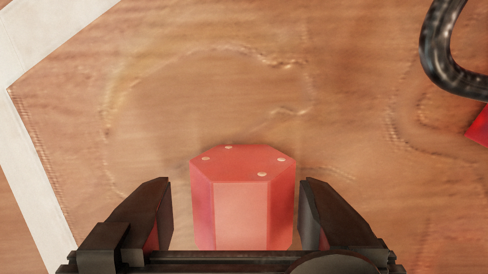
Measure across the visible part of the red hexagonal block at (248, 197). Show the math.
Real size ≈ 4.1 cm
Endpoints: (191, 197), (294, 197)
Apparent size = 294 - 191 = 103 px
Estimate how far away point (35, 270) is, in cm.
17.5
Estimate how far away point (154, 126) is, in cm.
14.7
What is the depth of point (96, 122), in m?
0.147
